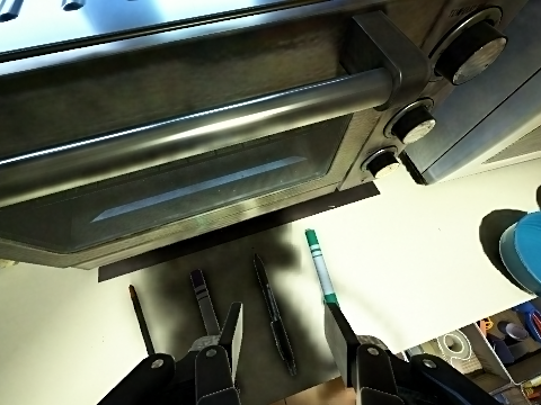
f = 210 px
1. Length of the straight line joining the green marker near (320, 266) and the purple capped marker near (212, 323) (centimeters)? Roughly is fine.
15 cm.
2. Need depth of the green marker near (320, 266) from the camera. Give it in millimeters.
276 mm.
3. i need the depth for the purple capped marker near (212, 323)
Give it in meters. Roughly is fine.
0.25 m.
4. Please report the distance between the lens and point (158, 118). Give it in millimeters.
115 mm.
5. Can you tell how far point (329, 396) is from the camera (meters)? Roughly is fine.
0.94 m.
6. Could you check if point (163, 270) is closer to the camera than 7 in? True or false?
False.
